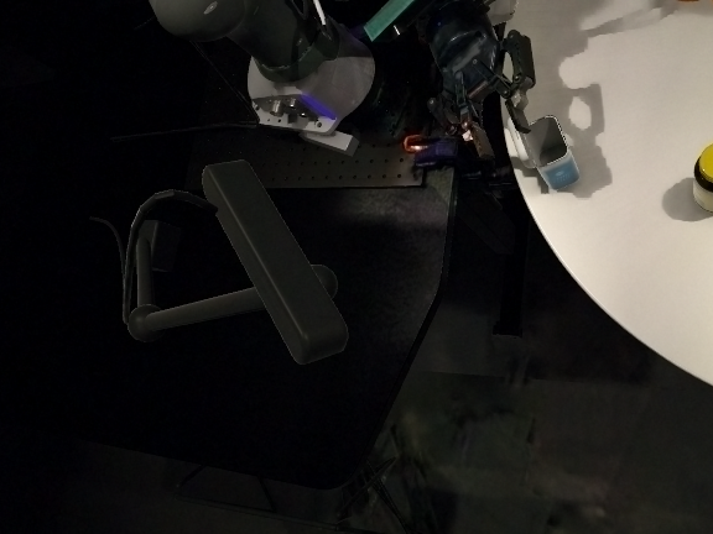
(1) distance the point at (535, 349) and the point at (167, 372)
I need it in meters.
Solution: 1.06 m
(2) The small container at pixel (539, 152) is less than 1.3 m from camera, true?
Solution: yes
(3) How far from the camera would you say the point at (87, 52) is (meters)?
Solution: 1.41 m
(4) what is distance of the point at (164, 56) to the camera
I need it in meters.
Solution: 1.30 m
(5) The point at (214, 89) or the point at (583, 409), which one's closer?
Solution: the point at (214, 89)
